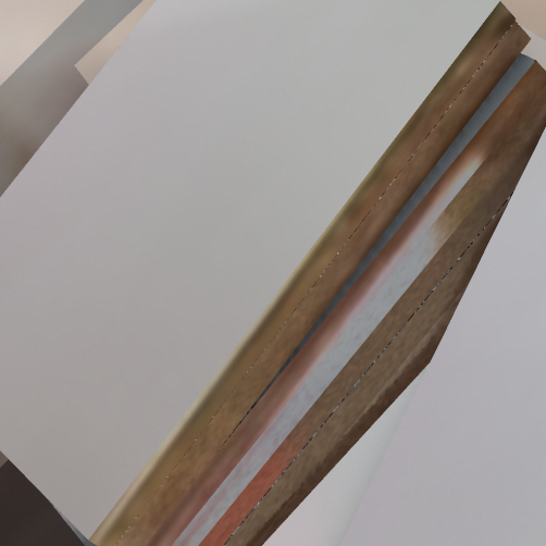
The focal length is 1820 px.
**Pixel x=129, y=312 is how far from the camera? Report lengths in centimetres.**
Depth: 79.7cm.

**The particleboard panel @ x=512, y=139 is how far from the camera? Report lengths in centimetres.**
Depth: 76.3cm.

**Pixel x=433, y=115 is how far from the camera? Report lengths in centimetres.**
Depth: 74.9cm.

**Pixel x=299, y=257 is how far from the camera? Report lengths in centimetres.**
Depth: 74.1cm.

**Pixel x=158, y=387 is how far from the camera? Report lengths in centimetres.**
Depth: 75.4cm.

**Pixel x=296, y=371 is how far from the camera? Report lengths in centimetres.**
Depth: 75.2cm.

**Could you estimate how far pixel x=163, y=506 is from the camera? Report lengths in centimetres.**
Somewhere near 74.3cm.

